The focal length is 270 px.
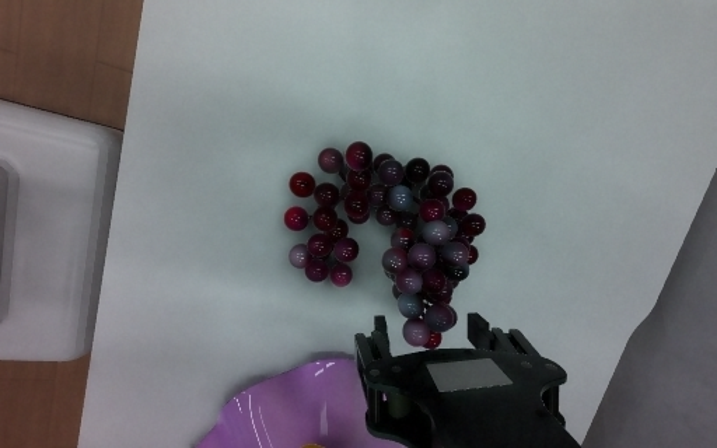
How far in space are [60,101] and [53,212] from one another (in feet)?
1.382

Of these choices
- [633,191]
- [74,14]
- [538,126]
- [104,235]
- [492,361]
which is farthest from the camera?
[74,14]

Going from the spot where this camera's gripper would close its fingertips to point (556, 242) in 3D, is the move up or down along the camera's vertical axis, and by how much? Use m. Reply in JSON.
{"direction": "up", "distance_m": 0.054}

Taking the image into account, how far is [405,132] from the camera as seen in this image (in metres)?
0.214

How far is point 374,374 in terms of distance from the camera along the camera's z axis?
4.76 inches

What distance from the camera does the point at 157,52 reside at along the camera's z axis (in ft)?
0.526

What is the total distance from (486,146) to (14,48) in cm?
109.7

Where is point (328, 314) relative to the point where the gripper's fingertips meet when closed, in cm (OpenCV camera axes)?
(-7.3, 0.3, 3.8)

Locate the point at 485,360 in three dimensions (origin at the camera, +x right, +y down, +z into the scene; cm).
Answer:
(6.0, 6.5, 12.9)

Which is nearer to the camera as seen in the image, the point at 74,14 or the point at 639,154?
the point at 639,154

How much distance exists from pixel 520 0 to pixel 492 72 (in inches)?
2.27

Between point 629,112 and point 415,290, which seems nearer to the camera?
point 415,290

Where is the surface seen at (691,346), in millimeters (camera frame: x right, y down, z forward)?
(410, 151, 334)

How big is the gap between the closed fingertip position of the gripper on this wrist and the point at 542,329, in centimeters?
20.8

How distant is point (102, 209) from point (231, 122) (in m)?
0.546

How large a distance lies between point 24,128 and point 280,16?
592 mm

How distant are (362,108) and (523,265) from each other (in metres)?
0.226

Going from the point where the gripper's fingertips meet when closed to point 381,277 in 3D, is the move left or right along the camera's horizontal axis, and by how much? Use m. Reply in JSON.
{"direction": "left", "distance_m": 0.028}

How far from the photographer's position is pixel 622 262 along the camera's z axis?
1.073 ft

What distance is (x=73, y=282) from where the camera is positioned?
0.528m

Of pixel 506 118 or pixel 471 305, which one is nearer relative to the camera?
pixel 506 118

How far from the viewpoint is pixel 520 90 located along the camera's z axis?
0.774 ft

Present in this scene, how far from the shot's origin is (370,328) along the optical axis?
0.800 ft

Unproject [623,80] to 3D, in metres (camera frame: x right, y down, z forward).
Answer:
(0.261, -0.141, 0.267)

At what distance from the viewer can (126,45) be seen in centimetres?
71.7

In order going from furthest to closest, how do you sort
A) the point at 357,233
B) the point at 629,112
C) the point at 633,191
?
the point at 633,191 → the point at 629,112 → the point at 357,233

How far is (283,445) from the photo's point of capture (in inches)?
7.59
